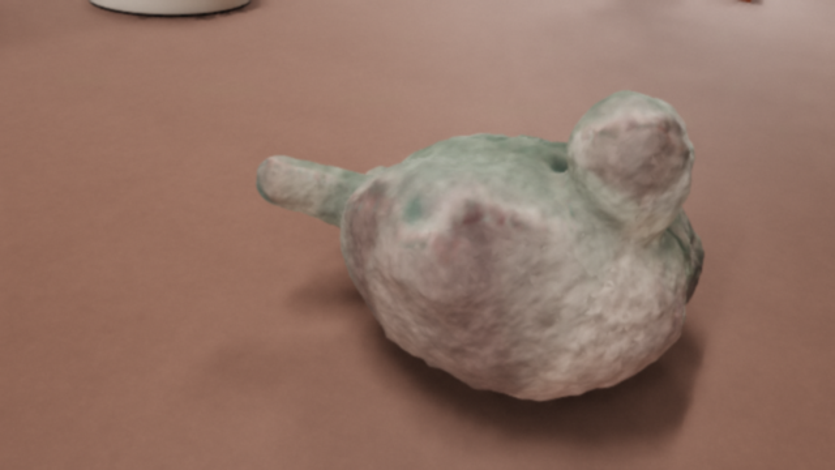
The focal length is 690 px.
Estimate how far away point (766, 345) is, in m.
0.210
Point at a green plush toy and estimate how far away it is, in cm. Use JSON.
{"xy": [471, 247], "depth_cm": 15.2}
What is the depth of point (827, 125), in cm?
38.2
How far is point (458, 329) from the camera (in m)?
0.154
